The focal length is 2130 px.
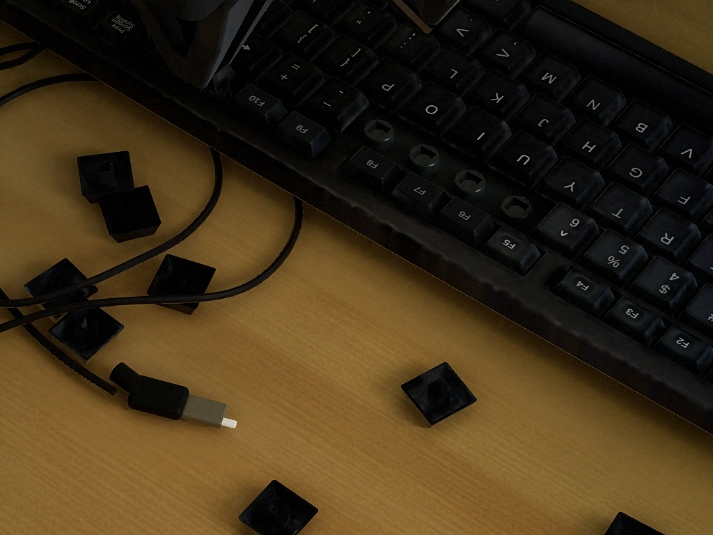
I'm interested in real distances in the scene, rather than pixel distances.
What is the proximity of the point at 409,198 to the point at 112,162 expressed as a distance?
10.5 centimetres

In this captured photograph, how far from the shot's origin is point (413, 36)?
2.497 ft

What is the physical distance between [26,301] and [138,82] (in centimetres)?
9.6

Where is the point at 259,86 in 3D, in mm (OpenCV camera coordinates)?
(-34, -63, 747)

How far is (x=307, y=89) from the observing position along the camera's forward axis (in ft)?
2.449

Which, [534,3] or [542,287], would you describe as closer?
[542,287]

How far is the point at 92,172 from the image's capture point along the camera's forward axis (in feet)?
2.439

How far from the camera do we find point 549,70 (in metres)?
0.753

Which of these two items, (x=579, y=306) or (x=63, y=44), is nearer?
(x=579, y=306)

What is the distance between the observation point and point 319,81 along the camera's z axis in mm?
751

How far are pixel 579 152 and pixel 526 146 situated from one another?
1.8 centimetres

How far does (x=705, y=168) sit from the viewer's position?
73.3cm

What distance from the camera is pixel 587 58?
0.758 metres

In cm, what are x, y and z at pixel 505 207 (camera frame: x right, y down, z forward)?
(5.0, -2.0, 72.0)

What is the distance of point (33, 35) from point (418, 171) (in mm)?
151

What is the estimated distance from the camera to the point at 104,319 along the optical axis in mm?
702

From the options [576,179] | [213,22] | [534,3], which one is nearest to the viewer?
[213,22]
